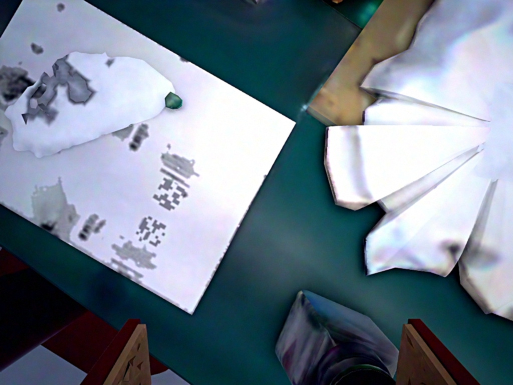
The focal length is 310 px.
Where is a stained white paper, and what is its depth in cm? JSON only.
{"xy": [149, 192], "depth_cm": 27.3}
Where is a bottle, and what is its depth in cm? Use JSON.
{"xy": [298, 340], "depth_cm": 22.7}
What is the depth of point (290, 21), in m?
0.28
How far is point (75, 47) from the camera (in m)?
0.28
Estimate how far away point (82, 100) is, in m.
0.27
